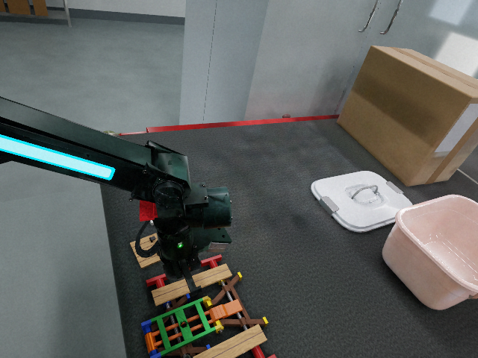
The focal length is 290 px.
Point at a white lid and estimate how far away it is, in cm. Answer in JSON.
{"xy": [360, 198], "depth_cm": 91.4}
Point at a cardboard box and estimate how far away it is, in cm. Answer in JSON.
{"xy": [429, 139], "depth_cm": 95.0}
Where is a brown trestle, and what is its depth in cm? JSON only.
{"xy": [210, 303], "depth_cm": 57.6}
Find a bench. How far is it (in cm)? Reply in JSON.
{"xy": [243, 341], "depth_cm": 52.4}
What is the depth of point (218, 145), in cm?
103.7
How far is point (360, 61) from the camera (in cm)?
141.8
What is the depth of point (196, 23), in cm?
169.3
